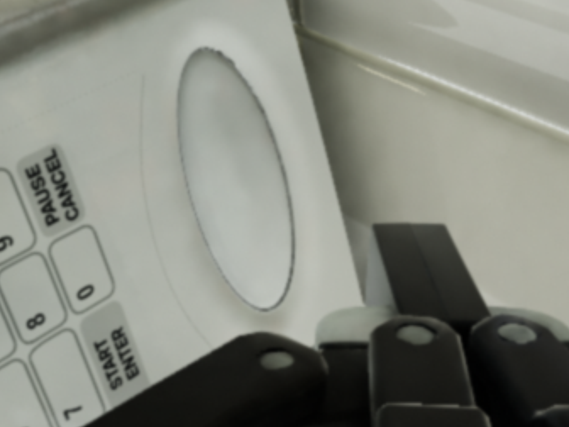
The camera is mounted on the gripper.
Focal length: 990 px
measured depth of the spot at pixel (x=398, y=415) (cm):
10
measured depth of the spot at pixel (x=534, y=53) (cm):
20
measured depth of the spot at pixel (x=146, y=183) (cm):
21
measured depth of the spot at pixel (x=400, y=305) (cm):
14
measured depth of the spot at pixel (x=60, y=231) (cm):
20
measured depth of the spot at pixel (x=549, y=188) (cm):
22
